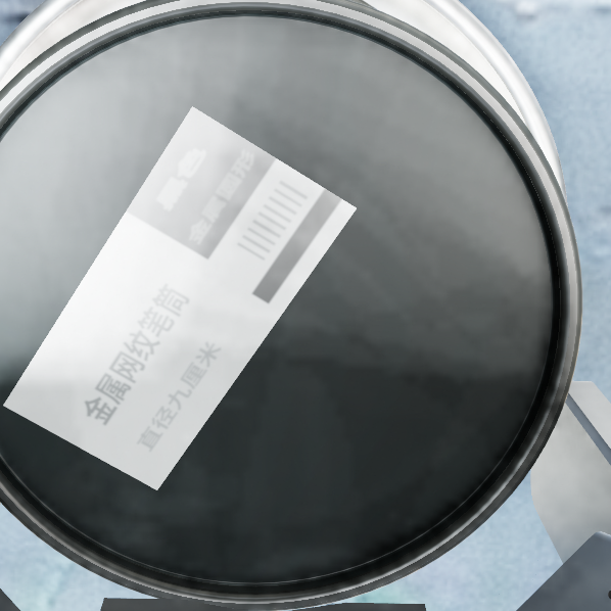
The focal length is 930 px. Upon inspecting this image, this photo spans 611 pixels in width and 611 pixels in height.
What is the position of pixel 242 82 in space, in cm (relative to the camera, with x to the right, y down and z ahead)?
(-0.7, -2.6, 10.8)

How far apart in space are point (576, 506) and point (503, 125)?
0.055 m

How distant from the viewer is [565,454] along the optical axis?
0.135m

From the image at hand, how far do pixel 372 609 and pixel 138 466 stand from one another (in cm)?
4.6

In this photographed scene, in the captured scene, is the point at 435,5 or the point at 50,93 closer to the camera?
the point at 50,93

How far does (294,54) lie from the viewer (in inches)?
4.21

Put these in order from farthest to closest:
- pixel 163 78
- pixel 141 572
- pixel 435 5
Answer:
1. pixel 435 5
2. pixel 141 572
3. pixel 163 78

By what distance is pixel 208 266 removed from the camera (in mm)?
115

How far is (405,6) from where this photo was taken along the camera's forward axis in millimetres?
198

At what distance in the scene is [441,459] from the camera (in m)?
0.124

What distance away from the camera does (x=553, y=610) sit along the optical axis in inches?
3.07

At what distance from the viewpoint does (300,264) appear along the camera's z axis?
0.377 feet

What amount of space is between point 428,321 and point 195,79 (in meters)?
0.042

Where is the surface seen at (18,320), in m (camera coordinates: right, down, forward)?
(-0.036, 0.002, 0.116)

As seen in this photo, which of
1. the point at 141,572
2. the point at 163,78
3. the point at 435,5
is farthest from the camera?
the point at 435,5

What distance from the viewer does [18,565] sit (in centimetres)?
23.5

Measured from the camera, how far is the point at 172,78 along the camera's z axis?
10.7 cm

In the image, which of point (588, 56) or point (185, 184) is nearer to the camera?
point (185, 184)

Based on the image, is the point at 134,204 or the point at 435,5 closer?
the point at 134,204

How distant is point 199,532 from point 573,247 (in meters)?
0.062

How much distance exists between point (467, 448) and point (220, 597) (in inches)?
1.57

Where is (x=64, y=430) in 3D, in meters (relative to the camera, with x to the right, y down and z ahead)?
(-0.032, 0.017, 0.121)
